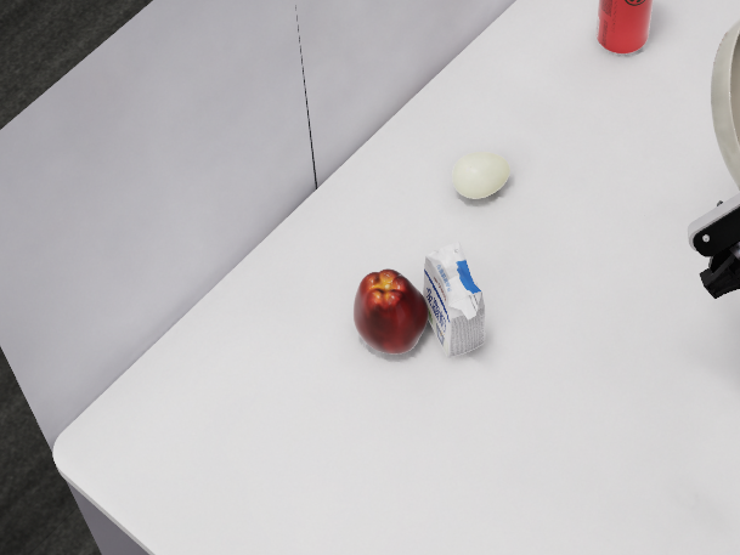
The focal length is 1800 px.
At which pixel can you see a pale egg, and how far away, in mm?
(489, 173), 1848 mm

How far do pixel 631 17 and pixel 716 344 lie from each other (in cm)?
36.6

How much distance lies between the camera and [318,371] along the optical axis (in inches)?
70.48

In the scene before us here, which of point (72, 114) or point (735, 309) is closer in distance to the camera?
point (72, 114)

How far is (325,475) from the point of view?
1.73 m

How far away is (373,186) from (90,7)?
1258 millimetres

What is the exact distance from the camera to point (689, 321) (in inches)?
70.81

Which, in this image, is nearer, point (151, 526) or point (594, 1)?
point (151, 526)

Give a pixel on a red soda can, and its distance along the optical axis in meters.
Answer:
(615, 3), 1.892 meters

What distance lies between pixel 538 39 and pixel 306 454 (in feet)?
1.81

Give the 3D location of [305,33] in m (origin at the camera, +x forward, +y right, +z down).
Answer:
(1.693, -0.061, -0.230)

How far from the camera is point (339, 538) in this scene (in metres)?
1.70

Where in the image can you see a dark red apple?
(397, 316)

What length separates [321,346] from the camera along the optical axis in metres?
1.80

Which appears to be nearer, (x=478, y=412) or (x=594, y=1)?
(x=478, y=412)

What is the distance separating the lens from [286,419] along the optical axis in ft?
5.79

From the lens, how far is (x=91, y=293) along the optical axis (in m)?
1.67

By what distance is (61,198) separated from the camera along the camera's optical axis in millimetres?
1530

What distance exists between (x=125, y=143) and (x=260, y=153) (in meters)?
0.23

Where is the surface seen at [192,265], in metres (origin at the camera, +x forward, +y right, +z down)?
(1.787, -0.176, -0.012)
